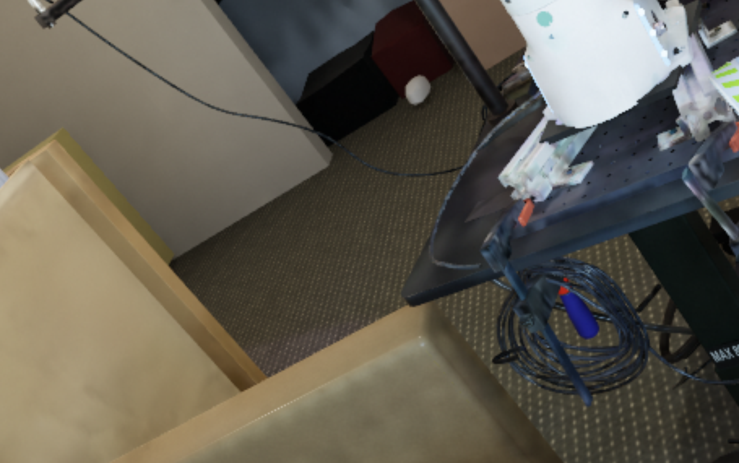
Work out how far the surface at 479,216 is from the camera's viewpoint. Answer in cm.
129 centimetres
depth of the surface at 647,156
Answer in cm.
112 centimetres
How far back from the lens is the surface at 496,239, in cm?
113 centimetres
